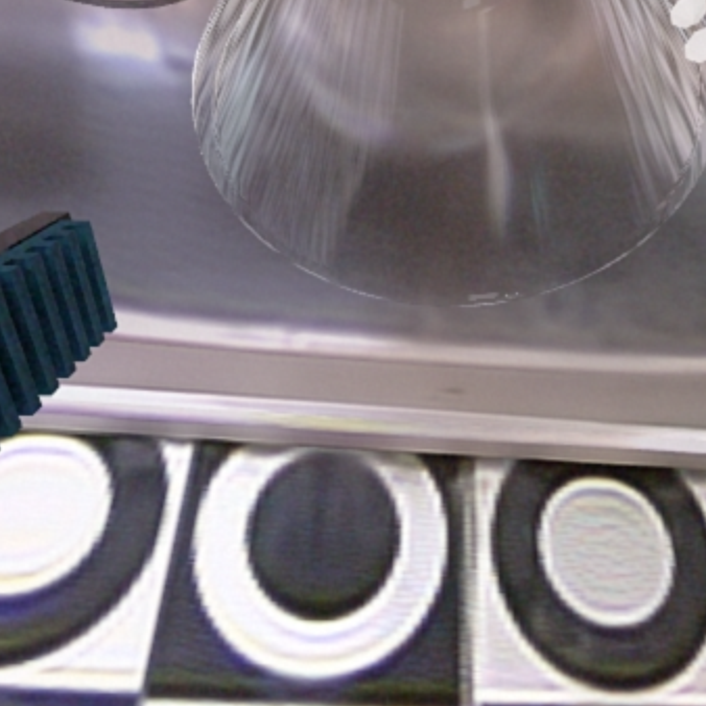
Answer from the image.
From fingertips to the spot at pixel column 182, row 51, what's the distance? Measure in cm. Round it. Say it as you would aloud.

twelve centimetres

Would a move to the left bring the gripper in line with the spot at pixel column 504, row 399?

no

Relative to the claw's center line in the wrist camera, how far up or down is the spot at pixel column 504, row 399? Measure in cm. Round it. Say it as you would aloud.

down: eight centimetres

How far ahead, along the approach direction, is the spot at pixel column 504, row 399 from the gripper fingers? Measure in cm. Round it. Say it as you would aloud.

eight centimetres

